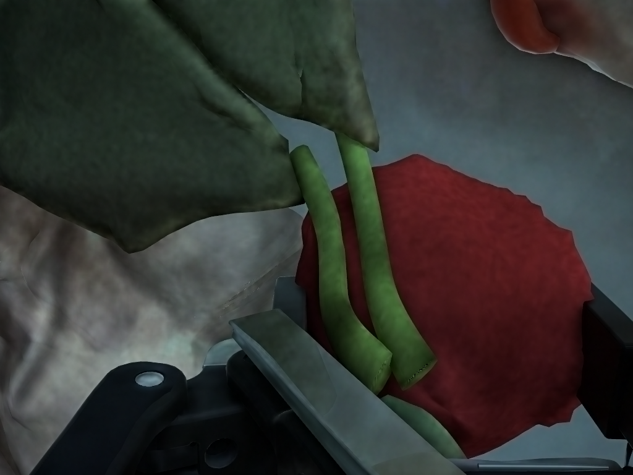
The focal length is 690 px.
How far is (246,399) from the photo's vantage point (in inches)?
4.38

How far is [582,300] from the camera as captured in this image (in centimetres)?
14.7

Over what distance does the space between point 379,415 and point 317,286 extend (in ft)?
0.21

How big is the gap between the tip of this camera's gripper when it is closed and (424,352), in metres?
0.04

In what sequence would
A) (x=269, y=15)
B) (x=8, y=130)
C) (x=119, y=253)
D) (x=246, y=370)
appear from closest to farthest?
1. (x=246, y=370)
2. (x=269, y=15)
3. (x=8, y=130)
4. (x=119, y=253)

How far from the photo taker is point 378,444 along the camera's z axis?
84 millimetres

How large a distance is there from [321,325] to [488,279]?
0.121 ft

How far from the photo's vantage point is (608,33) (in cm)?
17.1

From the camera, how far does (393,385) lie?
5.59 inches

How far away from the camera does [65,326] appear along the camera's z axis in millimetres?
206

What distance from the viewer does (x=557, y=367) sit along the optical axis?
0.15 metres

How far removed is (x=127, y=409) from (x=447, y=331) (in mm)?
65

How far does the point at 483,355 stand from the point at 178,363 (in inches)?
4.32

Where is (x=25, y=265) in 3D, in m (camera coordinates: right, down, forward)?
(-0.086, 0.008, 0.202)

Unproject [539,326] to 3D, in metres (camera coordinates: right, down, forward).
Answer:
(0.048, 0.019, 0.147)

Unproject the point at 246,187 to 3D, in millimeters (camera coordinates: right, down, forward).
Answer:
(-16, -12, 160)

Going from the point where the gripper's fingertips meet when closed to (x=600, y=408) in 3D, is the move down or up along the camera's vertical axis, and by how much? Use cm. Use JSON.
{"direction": "down", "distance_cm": 1.8}

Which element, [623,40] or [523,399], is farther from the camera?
[623,40]

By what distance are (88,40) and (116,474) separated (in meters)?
0.10

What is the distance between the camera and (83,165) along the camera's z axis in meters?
0.16

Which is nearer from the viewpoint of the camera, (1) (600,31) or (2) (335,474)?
(2) (335,474)

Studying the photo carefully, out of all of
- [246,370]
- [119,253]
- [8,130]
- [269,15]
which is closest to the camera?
[246,370]

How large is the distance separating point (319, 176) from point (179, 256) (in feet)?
0.26

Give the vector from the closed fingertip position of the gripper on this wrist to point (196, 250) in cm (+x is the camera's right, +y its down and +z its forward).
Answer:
(-6.6, -1.2, 5.2)

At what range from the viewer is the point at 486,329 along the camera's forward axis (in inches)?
5.55

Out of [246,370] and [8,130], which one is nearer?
[246,370]

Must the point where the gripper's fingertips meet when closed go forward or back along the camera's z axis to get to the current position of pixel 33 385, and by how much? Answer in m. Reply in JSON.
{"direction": "forward", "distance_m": 0.029}
